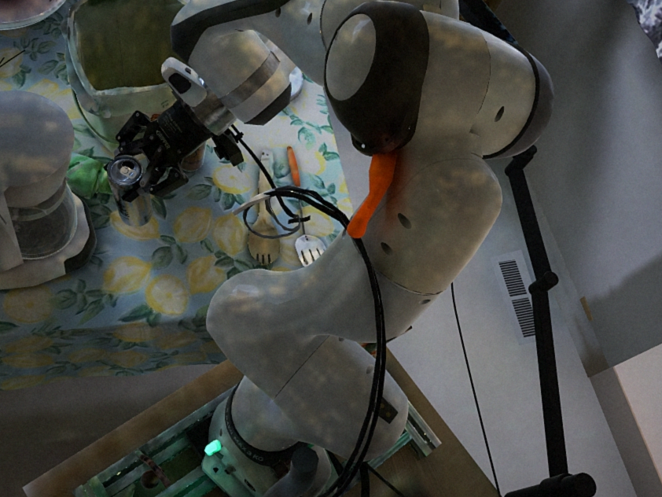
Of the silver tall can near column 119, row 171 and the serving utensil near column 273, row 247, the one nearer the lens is the silver tall can.
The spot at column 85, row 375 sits 4.3 ft from the camera.
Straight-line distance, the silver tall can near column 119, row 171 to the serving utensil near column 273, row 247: 1.2 ft.
